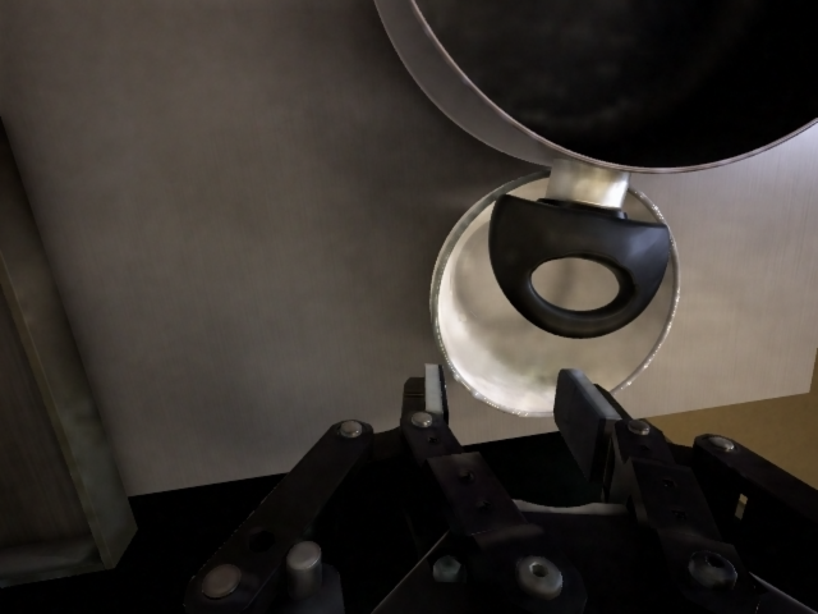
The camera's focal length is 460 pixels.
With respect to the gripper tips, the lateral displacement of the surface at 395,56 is 41 millimeters left.
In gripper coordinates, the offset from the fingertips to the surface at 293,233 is 104 millimeters left, 40 millimeters up and 127 millimeters forward.
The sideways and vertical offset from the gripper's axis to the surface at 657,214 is 89 millimeters right and 56 millimeters up.
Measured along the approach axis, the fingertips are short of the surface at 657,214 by 75 millimeters.
